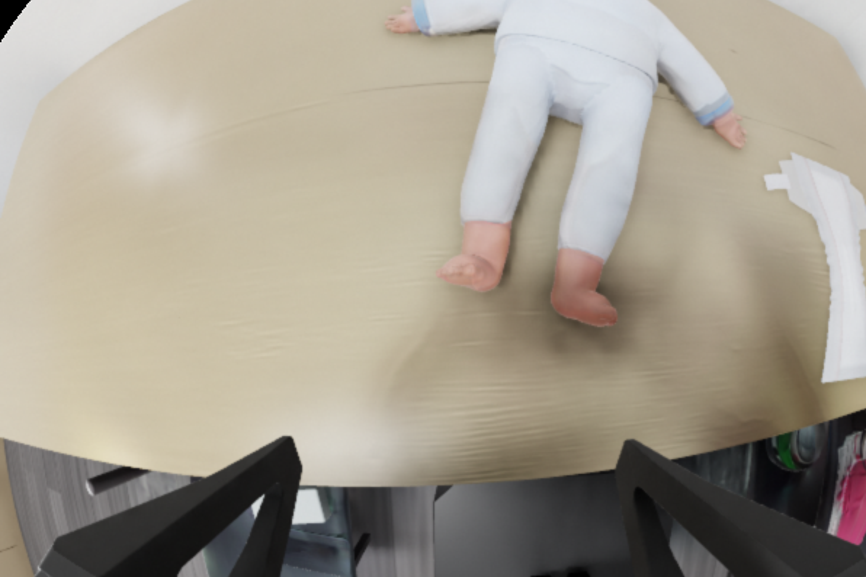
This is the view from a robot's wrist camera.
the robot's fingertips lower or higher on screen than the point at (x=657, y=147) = lower
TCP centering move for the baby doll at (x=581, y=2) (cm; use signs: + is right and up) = 11.7, 26.0
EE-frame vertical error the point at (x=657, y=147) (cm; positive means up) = 11.4
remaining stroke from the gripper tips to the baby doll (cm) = 30.0
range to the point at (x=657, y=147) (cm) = 34.9
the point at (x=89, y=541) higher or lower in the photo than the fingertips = lower
